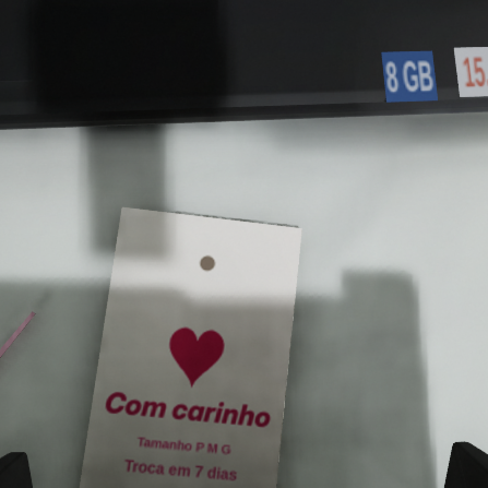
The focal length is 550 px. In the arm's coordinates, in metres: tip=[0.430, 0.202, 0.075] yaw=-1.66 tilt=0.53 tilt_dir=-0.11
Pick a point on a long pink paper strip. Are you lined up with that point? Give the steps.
Long pink paper strip: at (10, 341)
Where the gripper would land: (243, 443)
Gap right in the picture ≈ -0.060 m
Gap up in the picture ≈ 0.026 m
Picture right, in the arm's axes = (cos(yaw), sin(yaw)) = (cos(-1.66), sin(-1.66)) = (-0.089, -0.996)
Picture up, in the arm's axes = (-sin(yaw), cos(yaw)) = (0.996, -0.089)
Move = gap right * picture right + gap up * picture up = -0.060 * (-0.089, -0.996) + 0.026 * (0.996, -0.089) = (0.031, 0.057) m
Target = tip + move = (0.430, 0.202) + (0.031, 0.057) = (0.461, 0.259) m
Distance to move = sqrt(0.031^2 + 0.057^2) = 0.065 m
Lined up (within 0.02 m)? 0.065 >= 0.02, so no
